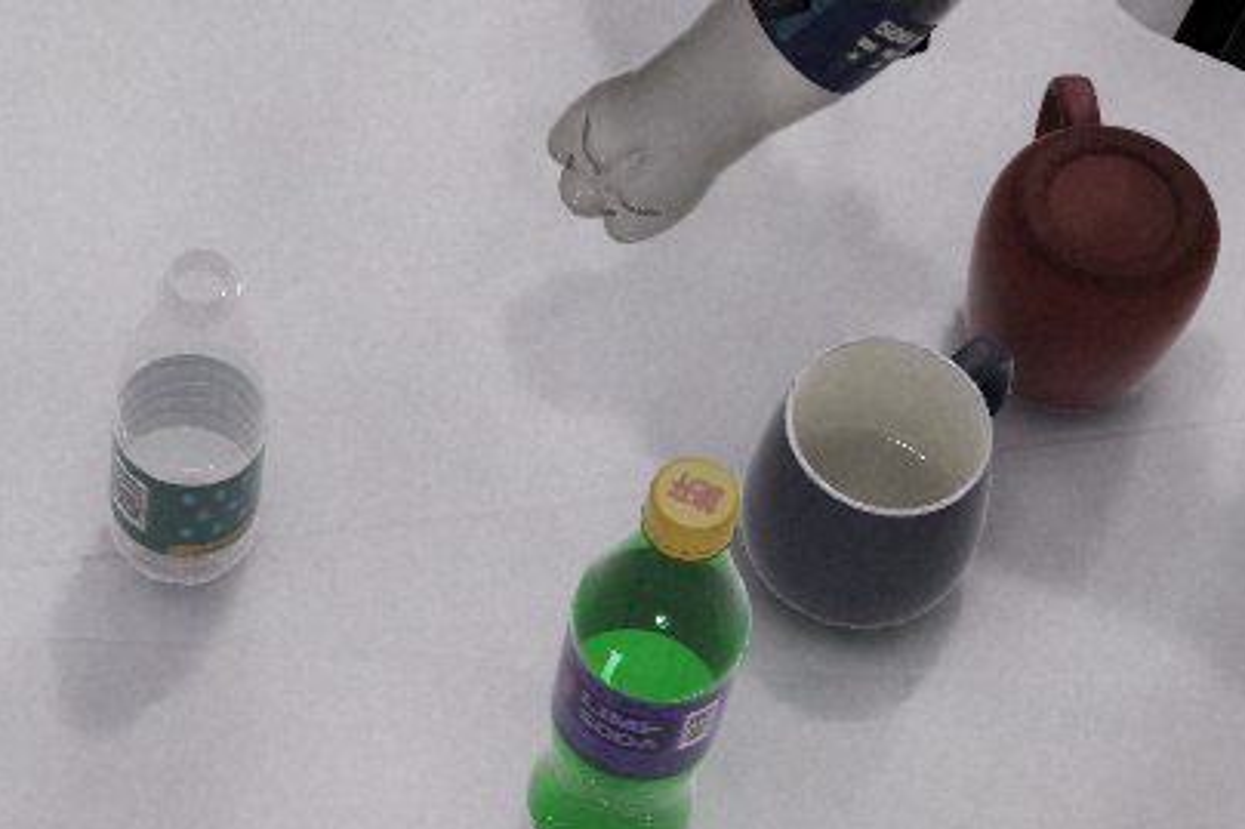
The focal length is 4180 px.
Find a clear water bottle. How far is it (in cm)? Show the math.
Position in the image: (180, 531)
Opposite edges: (114, 410), (267, 420)
Size in pixels = sqrt((267 - 114)^2 + (420 - 410)^2) = 153 px
Physical size ≈ 5.7 cm
Depth = focal length * physical size / size in pixels = 4180 * 5.7 / 153 = 155.7 cm
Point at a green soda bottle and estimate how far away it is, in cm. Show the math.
Position in the image: (642, 664)
Opposite edges: (551, 683), (720, 725)
Size in pixels = sqrt((720 - 551)^2 + (725 - 683)^2) = 174 px
Physical size ≈ 6.2 cm
Depth = focal length * physical size / size in pixels = 4180 * 6.2 / 174 = 148.9 cm
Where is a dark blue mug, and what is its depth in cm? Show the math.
Position in the image: (864, 522)
Opposite edges: (840, 625), (895, 336)
Size in pixels = sqrt((895 - 840)^2 + (625 - 336)^2) = 294 px
Physical size ≈ 11.2 cm
Depth = focal length * physical size / size in pixels = 4180 * 11.2 / 294 = 159.2 cm
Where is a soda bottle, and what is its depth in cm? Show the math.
Position in the image: (630, 152)
Opposite edges: (696, 15), (782, 129)
Size in pixels = sqrt((782 - 696)^2 + (129 - 15)^2) = 143 px
Physical size ≈ 5.4 cm
Depth = focal length * physical size / size in pixels = 4180 * 5.4 / 143 = 157.8 cm
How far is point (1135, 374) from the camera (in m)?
1.648
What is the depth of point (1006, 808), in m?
1.587
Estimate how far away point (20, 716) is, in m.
1.594
